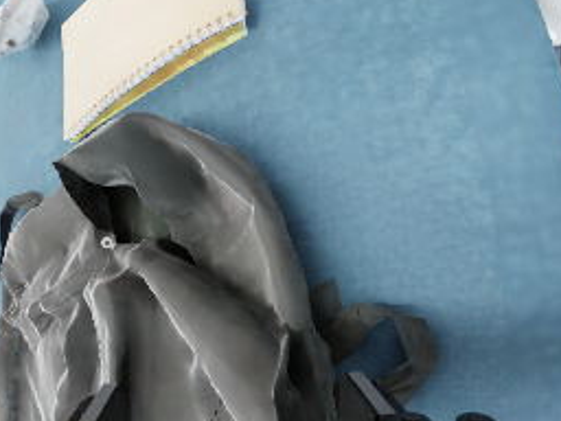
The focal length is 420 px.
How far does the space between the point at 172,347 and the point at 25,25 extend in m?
0.407

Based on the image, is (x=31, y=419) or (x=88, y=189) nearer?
(x=88, y=189)

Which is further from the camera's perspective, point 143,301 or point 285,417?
point 143,301

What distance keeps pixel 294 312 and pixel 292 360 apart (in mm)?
27

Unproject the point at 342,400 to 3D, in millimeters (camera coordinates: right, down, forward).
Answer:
(23, 66, 139)

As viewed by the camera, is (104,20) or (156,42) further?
(104,20)

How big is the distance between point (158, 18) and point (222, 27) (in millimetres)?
72

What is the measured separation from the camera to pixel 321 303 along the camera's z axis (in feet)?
0.761

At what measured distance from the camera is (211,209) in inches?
10.36

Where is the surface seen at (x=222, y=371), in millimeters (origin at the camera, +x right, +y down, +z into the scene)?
(-26, 74, 185)

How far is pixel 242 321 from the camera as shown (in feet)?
0.665

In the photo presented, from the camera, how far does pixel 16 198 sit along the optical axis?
39.7 cm

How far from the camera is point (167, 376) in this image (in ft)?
0.826

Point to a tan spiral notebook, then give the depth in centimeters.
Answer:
(136, 42), 31.6 centimeters

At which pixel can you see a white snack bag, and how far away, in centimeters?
(1, 40), 38.2 centimeters

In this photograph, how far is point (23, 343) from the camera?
39.3 centimetres

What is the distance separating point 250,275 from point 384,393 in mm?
127

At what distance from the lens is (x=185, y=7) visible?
29.2 centimetres

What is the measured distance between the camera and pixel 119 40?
0.332m
